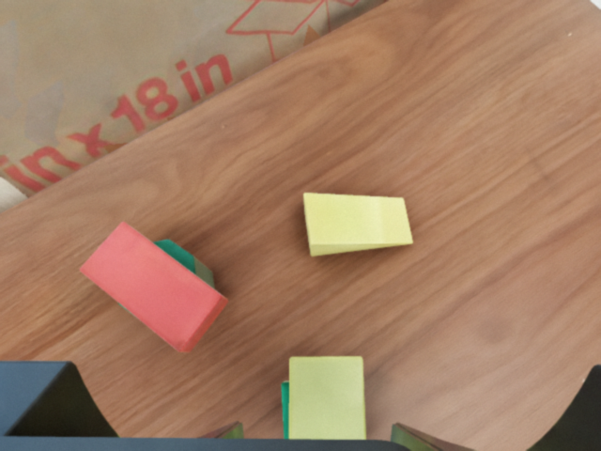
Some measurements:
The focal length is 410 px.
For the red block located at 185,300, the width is 2.9cm.
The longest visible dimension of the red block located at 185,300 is 6.2cm.
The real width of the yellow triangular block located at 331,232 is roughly 3.1cm.
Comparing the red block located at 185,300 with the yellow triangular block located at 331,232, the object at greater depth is the yellow triangular block.
